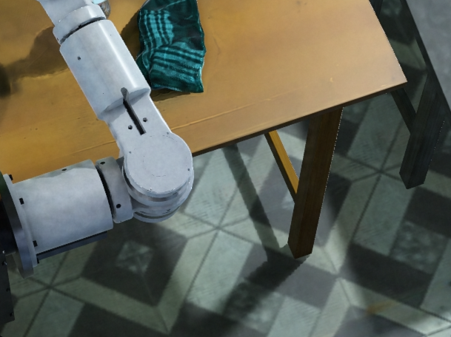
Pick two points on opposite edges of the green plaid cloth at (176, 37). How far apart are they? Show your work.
Actual span ≈ 12.4 cm
Endpoints: (139, 37), (204, 38)
Span in pixels = √((204 − 139)² + (38 − 37)²) = 65 px
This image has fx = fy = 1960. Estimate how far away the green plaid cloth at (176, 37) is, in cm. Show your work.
Depth = focal length × actual span ÷ span in pixels = 1960 × 12.4 ÷ 65 = 373.9 cm
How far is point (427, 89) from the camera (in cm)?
417.2
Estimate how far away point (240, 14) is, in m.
3.69
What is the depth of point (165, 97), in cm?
361.0
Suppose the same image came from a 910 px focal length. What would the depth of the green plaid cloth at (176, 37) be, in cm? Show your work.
Depth = focal length × actual span ÷ span in pixels = 910 × 12.4 ÷ 65 = 173.6 cm
